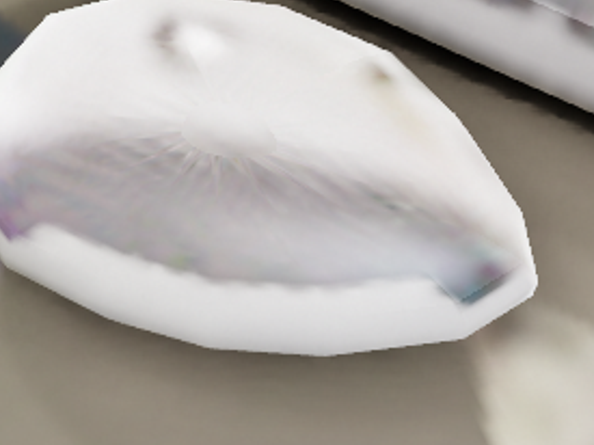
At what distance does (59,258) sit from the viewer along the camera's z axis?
0.176 meters

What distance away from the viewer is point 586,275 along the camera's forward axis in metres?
0.198

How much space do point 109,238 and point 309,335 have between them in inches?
0.93

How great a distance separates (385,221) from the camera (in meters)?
0.174

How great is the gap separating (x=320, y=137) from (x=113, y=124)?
0.022 metres

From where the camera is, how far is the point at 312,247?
0.173 meters

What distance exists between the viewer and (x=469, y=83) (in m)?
0.206

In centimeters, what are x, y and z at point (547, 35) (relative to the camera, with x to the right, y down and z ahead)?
(2.8, -2.1, 18.7)

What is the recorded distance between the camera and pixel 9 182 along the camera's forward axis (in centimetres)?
17.7

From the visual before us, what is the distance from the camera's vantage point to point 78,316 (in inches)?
7.62

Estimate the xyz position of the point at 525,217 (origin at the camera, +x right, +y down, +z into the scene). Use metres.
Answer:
(0.027, -0.001, 0.200)

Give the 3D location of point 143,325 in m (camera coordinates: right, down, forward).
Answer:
(-0.017, 0.011, 0.180)

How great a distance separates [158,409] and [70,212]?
0.029m

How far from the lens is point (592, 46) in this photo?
186mm

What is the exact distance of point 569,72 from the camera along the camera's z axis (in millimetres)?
189
